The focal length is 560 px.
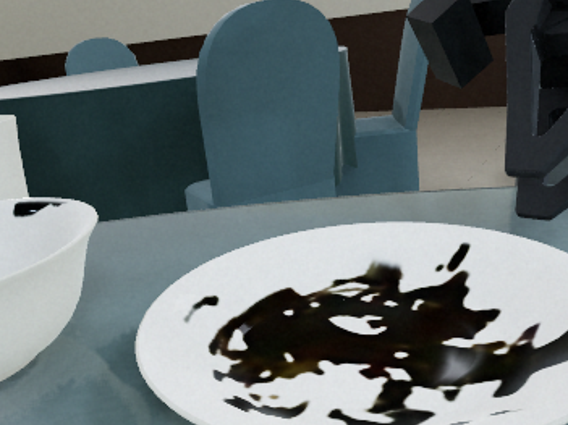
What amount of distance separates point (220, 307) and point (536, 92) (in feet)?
0.481

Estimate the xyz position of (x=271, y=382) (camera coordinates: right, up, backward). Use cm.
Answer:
(-0.4, -5.1, -16.1)

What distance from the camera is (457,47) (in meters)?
0.308

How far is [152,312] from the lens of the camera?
17.8 centimetres

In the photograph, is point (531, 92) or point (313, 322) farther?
point (531, 92)

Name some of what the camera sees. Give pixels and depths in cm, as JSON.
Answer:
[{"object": "white plate", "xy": [440, 301], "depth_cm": 19.9}]

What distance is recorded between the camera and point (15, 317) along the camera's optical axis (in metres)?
0.164

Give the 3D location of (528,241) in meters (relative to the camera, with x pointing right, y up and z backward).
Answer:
(0.087, -0.012, -0.201)

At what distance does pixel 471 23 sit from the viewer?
306 millimetres

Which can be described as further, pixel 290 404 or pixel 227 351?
pixel 227 351

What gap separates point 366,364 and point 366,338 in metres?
0.016

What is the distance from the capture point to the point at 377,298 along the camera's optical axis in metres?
0.207

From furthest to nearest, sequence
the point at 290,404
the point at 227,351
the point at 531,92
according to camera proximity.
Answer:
the point at 531,92
the point at 227,351
the point at 290,404

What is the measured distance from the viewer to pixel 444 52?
307 mm

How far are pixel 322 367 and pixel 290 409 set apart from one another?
0.023m

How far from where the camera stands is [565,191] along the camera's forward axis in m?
0.222

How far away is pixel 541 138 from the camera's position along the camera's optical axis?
0.687 ft

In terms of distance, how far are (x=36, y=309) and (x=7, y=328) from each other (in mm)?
11
